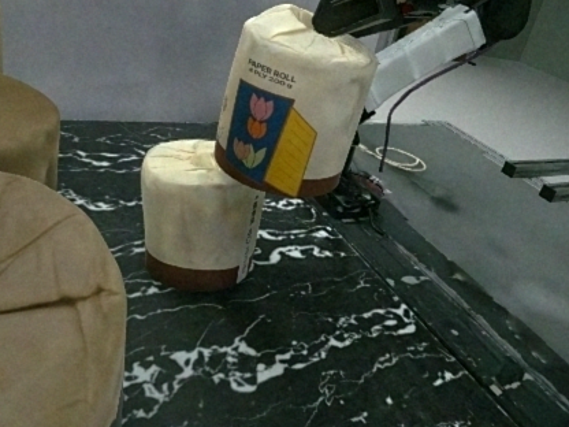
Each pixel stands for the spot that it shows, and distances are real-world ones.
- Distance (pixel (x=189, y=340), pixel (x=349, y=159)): 0.371 m
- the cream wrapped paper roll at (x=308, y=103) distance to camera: 0.353 m
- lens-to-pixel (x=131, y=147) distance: 0.748 m
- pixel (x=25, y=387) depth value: 0.092 m
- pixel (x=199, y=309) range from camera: 0.489 m
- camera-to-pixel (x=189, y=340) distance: 0.456 m
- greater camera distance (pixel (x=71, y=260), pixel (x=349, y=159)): pixel (x=349, y=159)
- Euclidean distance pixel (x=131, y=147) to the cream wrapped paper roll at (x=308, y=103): 0.457 m
